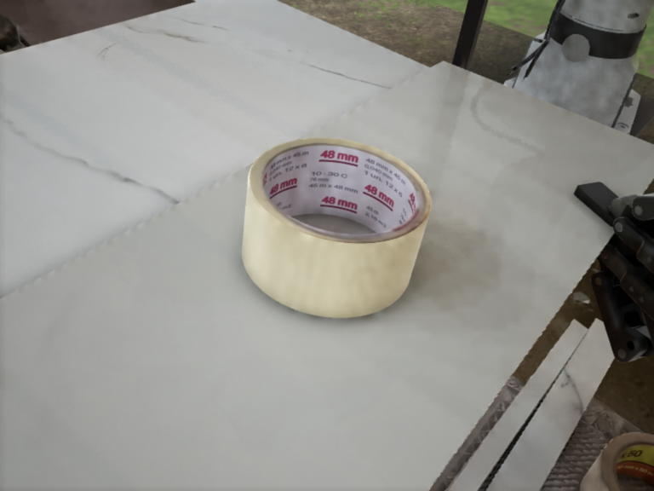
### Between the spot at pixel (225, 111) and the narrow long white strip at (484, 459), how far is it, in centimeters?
38.7 cm

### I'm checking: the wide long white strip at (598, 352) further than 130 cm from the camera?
no

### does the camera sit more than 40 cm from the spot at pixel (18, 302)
no

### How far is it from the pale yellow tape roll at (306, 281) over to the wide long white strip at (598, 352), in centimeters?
53.9 cm

